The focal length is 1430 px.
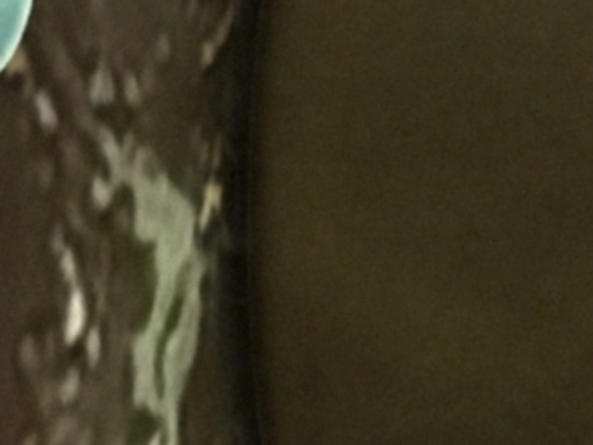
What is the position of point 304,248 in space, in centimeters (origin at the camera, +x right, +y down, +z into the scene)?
(0.1, 0.5, 25.7)

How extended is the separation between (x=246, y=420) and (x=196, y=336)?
0.03m

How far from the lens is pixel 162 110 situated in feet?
0.75

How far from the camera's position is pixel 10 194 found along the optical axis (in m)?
0.18

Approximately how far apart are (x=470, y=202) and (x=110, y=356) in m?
0.07

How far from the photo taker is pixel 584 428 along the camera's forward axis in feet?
0.81

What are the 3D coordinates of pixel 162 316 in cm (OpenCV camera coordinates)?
(-2.2, 1.5, 23.2)

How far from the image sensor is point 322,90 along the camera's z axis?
0.26m

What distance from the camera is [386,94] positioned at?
253mm

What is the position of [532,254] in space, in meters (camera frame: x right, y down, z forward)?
(0.040, 0.005, 0.243)

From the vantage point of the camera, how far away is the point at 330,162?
0.836 ft

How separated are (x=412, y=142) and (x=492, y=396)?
4.7 centimetres

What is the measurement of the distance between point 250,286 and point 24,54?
3.60 inches

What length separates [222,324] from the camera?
260 mm

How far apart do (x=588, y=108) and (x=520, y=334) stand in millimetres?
40

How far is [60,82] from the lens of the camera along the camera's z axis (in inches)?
7.64

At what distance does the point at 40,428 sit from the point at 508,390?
0.304ft

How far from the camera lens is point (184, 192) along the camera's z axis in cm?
24.0
